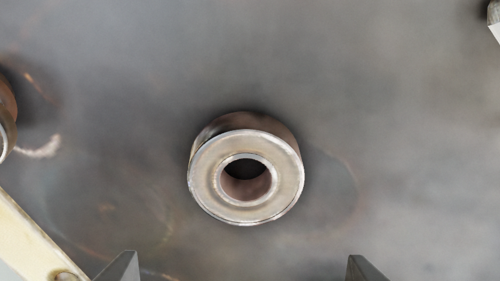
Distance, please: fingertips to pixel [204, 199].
Approx. 3.7cm

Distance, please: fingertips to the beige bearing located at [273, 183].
Approx. 3.7cm

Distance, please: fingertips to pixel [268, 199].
Approx. 3.7cm

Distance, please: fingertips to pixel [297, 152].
Approx. 4.1cm

